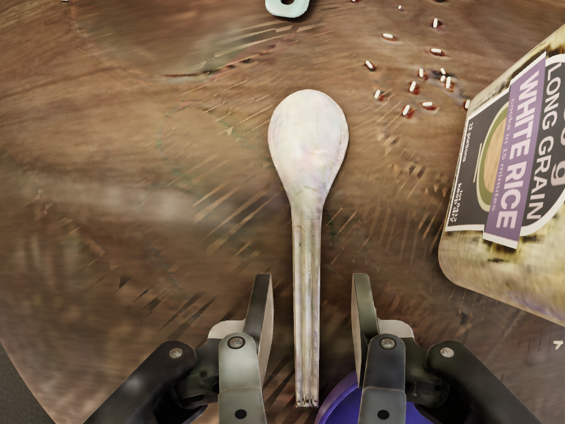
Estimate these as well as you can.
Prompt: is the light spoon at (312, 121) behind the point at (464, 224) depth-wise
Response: Yes

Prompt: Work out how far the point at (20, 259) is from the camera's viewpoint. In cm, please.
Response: It's roughly 18.9 centimeters from the lens.

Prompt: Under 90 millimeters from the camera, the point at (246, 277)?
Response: No

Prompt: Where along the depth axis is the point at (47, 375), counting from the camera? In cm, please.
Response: The camera is 18.5 centimeters from the point at (47, 375).

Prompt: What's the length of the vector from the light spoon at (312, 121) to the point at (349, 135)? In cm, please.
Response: Looks like 2.1 centimeters.

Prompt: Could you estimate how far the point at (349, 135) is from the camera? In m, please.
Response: It's roughly 0.177 meters from the lens.

